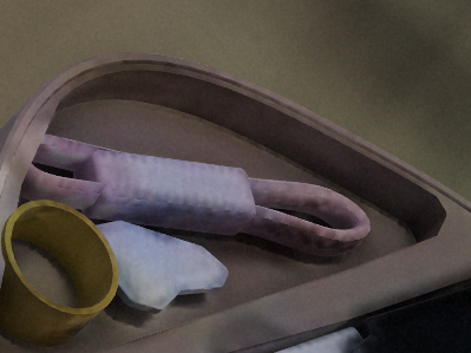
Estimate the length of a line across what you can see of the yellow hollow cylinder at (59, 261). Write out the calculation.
Real size ≈ 2.1 cm
Edges: (52, 346), (64, 204)
Size in pixels = √((64 - 52)² + (346 - 204)²) = 143 px
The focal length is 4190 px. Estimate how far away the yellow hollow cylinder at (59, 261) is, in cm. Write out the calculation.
Distance from the camera = focal length × real size / size in pixels = 4190 × 2.1 / 143 = 61.5 cm
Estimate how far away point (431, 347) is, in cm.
63.7
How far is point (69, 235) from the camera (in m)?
0.616
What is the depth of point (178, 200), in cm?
62.9
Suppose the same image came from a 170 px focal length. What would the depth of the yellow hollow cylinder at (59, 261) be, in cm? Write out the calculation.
Distance from the camera = focal length × real size / size in pixels = 170 × 2.1 / 143 = 2.5 cm
